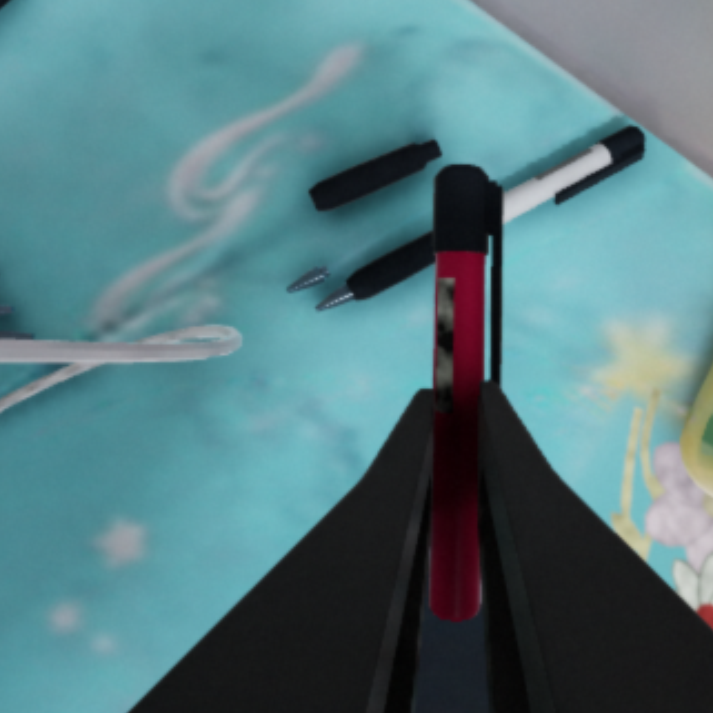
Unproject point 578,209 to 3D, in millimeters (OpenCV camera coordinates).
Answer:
(87, -58, 207)

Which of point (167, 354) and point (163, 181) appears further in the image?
point (163, 181)

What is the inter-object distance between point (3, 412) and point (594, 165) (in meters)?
0.222

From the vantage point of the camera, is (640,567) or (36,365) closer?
(640,567)

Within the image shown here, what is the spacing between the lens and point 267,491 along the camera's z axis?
21.2 cm

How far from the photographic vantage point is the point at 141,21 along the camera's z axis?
0.722ft

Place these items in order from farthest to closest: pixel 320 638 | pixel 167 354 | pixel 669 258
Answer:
pixel 669 258 → pixel 167 354 → pixel 320 638

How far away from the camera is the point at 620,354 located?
20.5 centimetres

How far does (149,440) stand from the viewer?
215 millimetres

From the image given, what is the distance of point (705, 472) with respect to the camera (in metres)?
0.182

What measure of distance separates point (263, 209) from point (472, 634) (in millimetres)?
160

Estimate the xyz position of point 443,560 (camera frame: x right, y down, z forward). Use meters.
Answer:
(0.017, 0.036, 0.112)

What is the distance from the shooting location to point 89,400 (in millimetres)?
217

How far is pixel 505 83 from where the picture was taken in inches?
8.27

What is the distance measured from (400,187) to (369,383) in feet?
0.241

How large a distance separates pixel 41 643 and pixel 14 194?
0.485 ft

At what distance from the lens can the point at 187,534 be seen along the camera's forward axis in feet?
0.701
